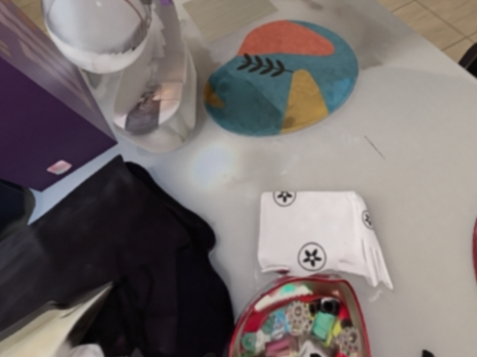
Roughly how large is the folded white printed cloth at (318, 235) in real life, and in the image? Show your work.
True size ~ 12.9 cm
Edges: (258, 230), (376, 240)
Size in the image = sqrt((376 - 258)**2 + (240 - 230)**2) = 118 px
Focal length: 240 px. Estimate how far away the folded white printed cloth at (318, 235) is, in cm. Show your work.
Depth = focal length * true size / size in the image = 240 * 12.9 / 118 = 26.2 cm
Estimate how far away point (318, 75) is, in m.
0.359
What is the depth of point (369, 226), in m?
0.266
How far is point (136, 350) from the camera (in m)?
0.198
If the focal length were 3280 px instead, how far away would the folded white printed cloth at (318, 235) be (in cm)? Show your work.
Depth = focal length * true size / size in the image = 3280 * 12.9 / 118 = 358.6 cm
